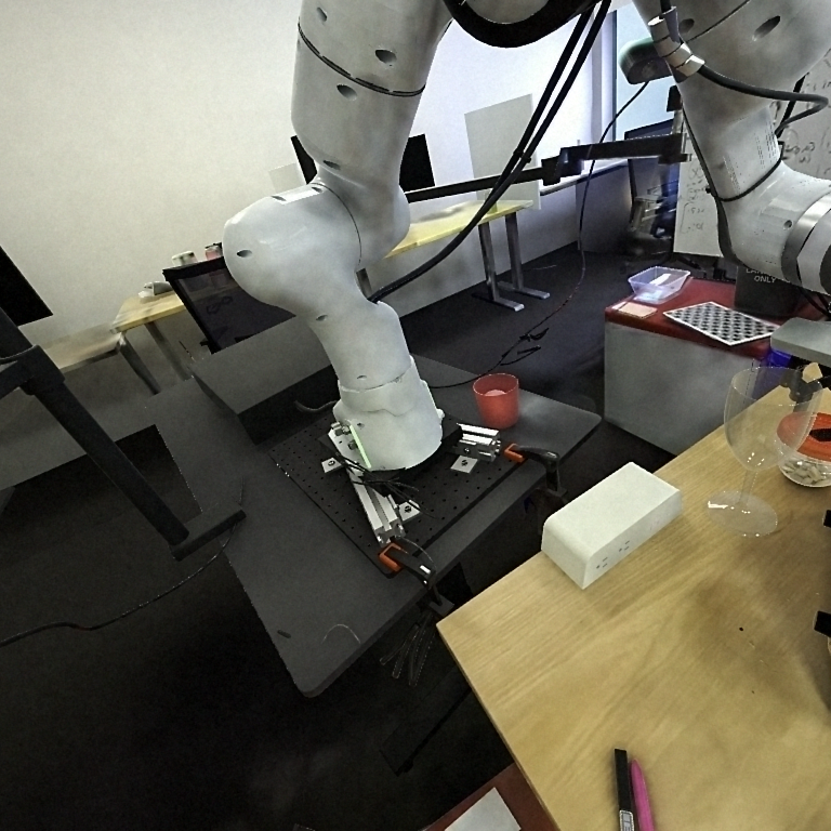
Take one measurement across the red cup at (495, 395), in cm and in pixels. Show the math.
Physical span ≈ 10.7 cm
Edges: (495, 374), (495, 429)
Span in pixels = 429 - 374 = 55 px
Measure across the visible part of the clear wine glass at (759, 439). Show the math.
Physical span ≈ 21.9 cm
Edges: (729, 532), (784, 368)
Span in pixels = √((784 - 729)² + (532 - 368)²) = 173 px
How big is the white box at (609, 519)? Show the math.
Physical span ≈ 18.3 cm
Edges: (554, 562), (661, 479)
Span in pixels = √((661 - 554)² + (562 - 479)²) = 135 px
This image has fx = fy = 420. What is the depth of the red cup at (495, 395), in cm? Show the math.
Distance = focal length · physical span / span in pixels = 420 · 10.7 / 55 = 81.7 cm
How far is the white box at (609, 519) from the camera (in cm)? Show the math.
Distance = focal length · physical span / span in pixels = 420 · 18.3 / 135 = 56.9 cm
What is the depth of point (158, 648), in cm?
145.4
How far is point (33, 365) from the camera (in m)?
0.50
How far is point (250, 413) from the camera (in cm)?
89.5
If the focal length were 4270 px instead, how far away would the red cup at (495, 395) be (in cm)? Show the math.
Distance = focal length · physical span / span in pixels = 4270 · 10.7 / 55 = 830.7 cm
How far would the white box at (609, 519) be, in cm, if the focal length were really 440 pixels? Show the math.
Distance = focal length · physical span / span in pixels = 440 · 18.3 / 135 = 59.6 cm
